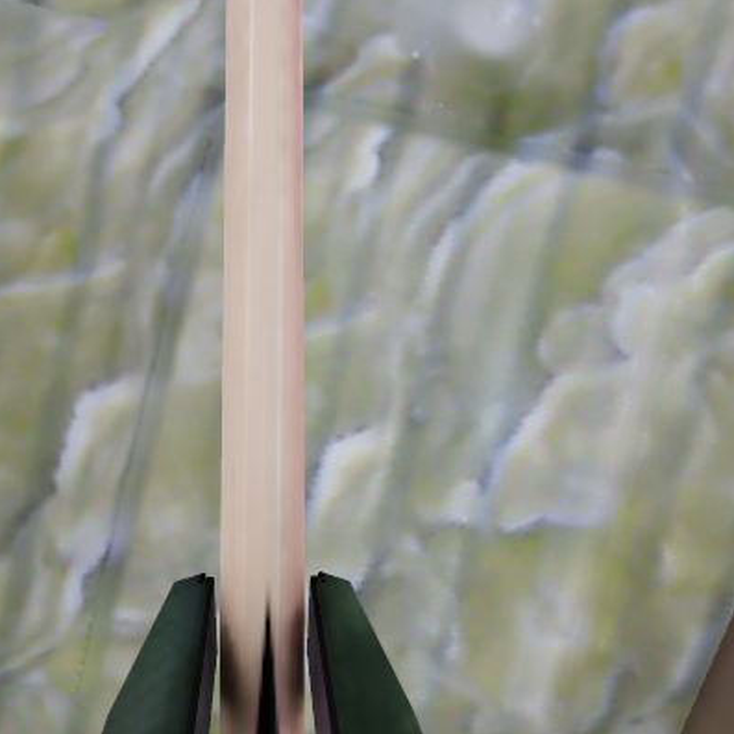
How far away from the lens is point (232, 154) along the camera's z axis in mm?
59

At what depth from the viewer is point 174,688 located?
70mm

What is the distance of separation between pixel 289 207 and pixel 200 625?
0.071m

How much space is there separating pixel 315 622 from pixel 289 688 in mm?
13

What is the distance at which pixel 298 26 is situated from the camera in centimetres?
5.6

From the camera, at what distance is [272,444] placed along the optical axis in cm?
7.3

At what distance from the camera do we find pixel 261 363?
0.068 meters

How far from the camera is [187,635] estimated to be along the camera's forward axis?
0.076 meters

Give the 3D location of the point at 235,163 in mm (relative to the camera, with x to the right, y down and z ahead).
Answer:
(-25, -33, 59)

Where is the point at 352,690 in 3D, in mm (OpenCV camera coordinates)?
(-10, 44, 78)

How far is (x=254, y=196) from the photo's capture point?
0.060m

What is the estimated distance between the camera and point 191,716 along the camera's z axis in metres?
0.068

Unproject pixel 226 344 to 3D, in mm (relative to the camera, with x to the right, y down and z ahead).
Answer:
(-29, -5, 69)

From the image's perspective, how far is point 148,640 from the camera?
0.074 metres
